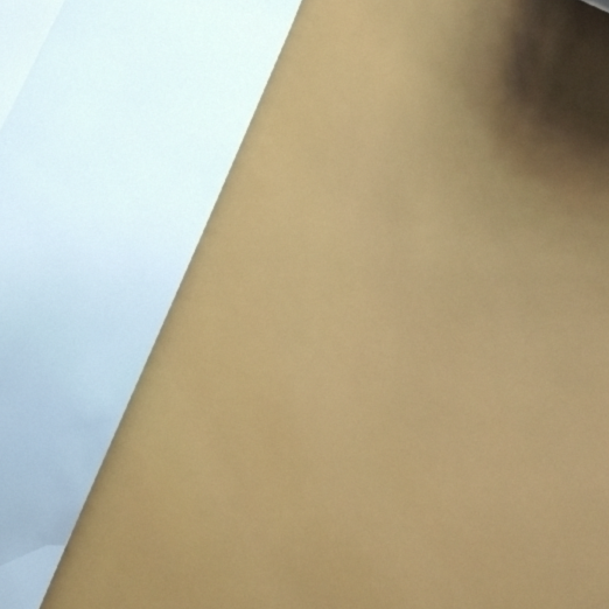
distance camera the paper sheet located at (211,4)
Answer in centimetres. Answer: The distance from the camera to the paper sheet located at (211,4) is 45.9 centimetres.
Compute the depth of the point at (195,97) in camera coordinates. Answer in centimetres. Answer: From where the picture was taken, the point at (195,97) is about 44.8 centimetres away.
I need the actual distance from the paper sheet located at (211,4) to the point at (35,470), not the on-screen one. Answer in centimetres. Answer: The paper sheet located at (211,4) and the point at (35,470) sit about 9.6 centimetres from each other.
